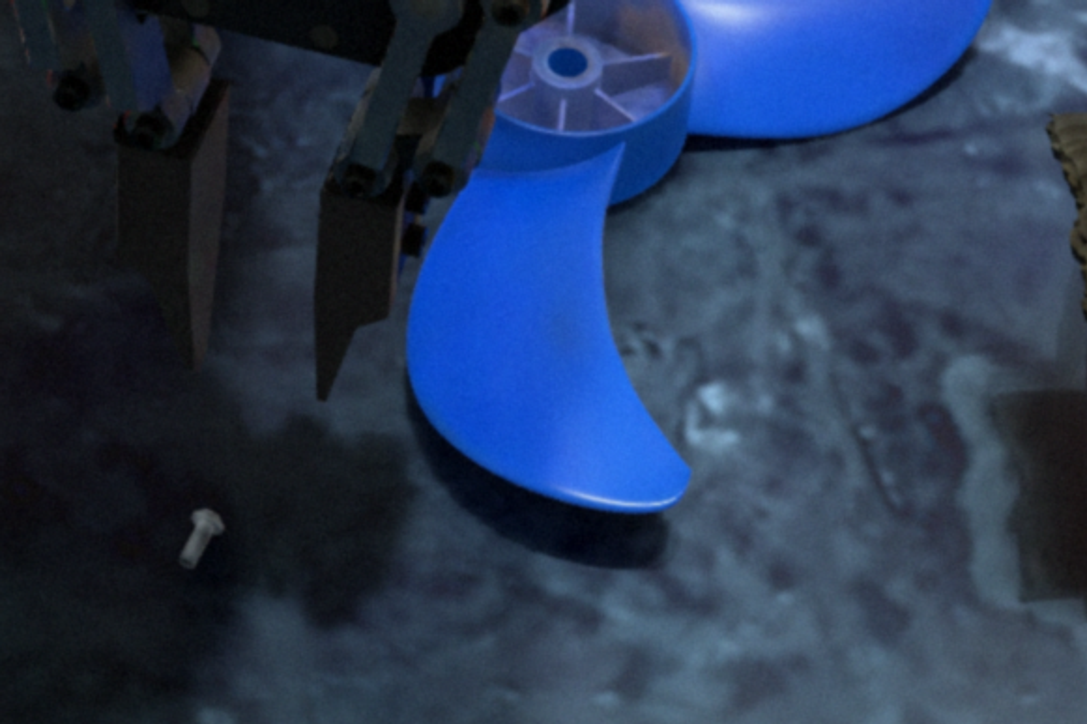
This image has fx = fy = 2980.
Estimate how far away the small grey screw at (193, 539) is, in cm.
49.7
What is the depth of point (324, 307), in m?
0.49
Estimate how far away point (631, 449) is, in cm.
52.5
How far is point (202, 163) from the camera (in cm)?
48.3
